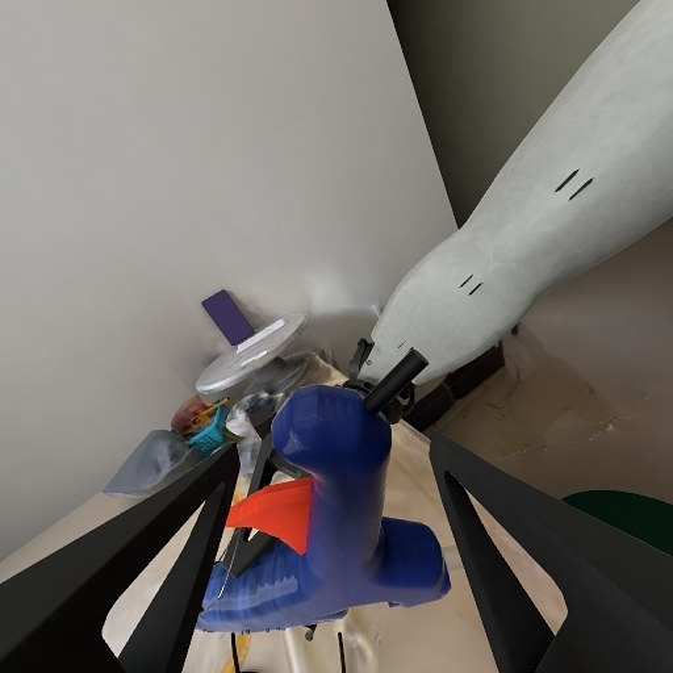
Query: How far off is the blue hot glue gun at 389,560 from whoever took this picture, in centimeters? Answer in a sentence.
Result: The blue hot glue gun at 389,560 sits 12.9cm from the camera.
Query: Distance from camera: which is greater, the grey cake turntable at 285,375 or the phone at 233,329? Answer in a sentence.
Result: Of the grey cake turntable at 285,375 and the phone at 233,329, the one with the larger depth is the phone.
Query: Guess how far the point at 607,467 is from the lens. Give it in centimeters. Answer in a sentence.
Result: From the lens, the point at 607,467 is about 85.5cm away.
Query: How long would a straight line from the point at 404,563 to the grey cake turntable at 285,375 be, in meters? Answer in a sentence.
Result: The vector from the point at 404,563 to the grey cake turntable at 285,375 has a length of 0.586m.
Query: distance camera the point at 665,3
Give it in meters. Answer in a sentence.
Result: The camera is separated from the point at 665,3 by 0.119m.
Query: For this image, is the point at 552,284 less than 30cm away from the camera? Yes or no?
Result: Yes
